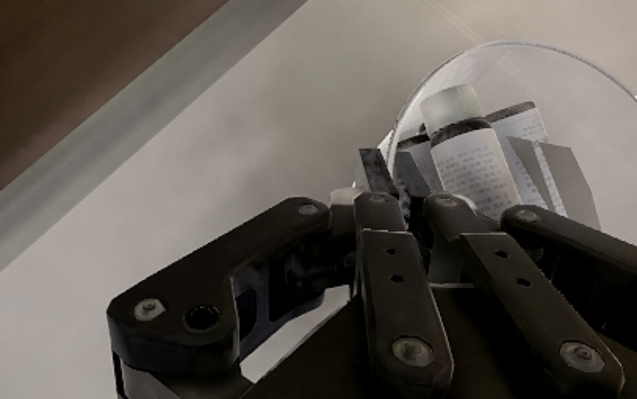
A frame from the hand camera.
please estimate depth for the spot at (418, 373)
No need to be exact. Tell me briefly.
It's 7 cm away.
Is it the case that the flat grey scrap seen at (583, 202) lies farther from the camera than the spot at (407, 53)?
no
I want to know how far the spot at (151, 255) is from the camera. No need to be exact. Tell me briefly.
It's about 23 cm away.
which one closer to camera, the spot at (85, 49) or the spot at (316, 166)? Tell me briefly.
Going with the spot at (316, 166).
